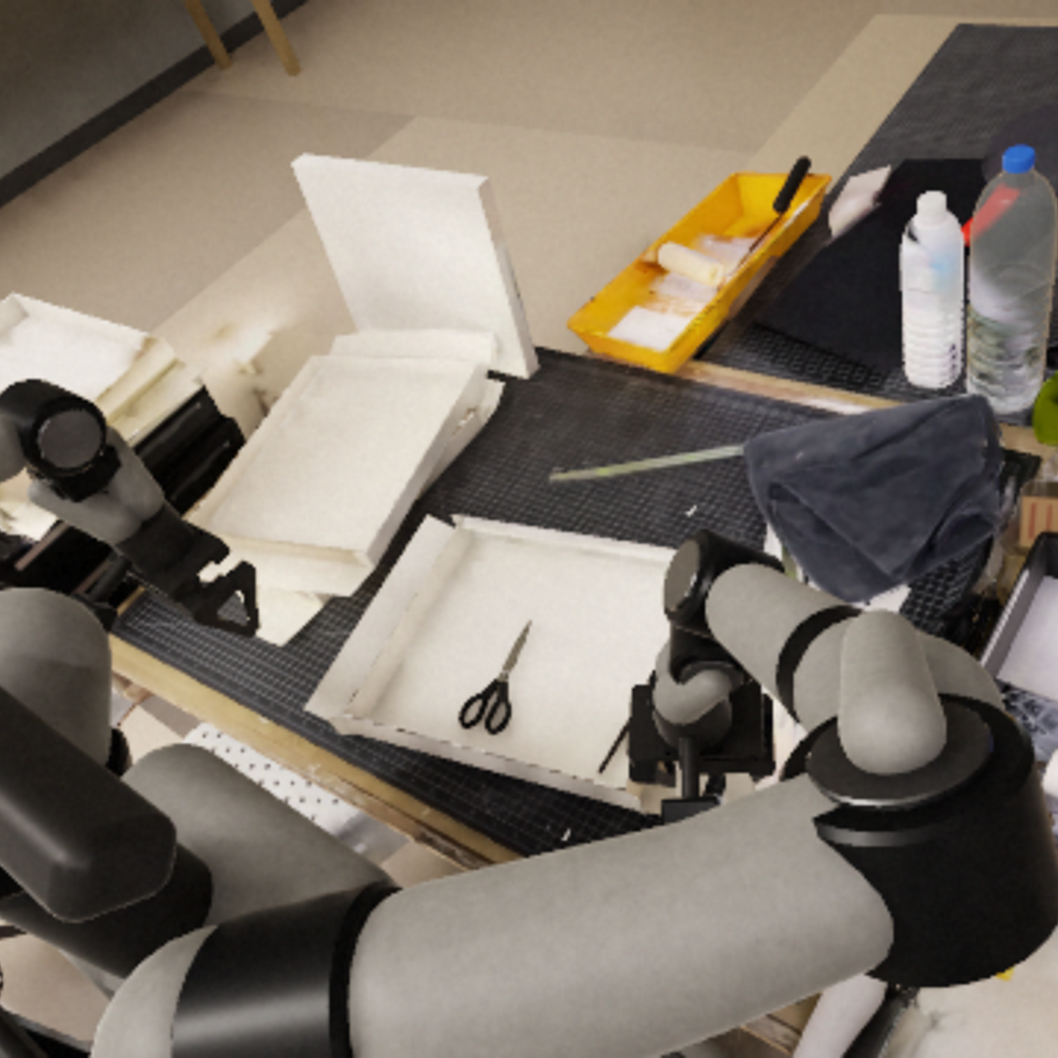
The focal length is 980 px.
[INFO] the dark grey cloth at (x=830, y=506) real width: 23.7 cm
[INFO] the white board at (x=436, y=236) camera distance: 121.2 cm
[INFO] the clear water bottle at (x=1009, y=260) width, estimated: 7.6 cm
